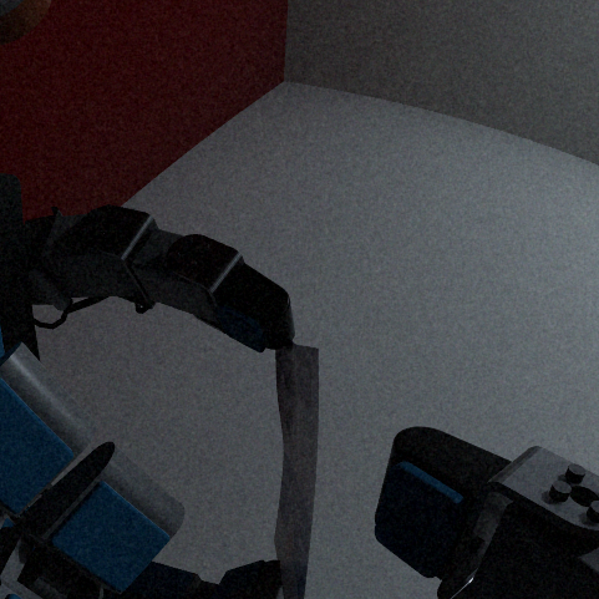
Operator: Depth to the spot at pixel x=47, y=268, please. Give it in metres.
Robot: Approx. 0.190 m.
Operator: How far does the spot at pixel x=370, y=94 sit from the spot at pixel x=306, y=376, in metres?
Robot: Approx. 1.682 m.
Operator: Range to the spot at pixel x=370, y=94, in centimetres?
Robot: Approx. 160.6 cm.
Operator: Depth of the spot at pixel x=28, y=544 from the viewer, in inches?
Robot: Approx. 3.3 in.
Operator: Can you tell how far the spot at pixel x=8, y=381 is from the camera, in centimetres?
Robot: Approx. 7.8 cm.
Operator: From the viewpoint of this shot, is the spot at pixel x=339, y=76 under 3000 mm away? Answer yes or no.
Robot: Yes.
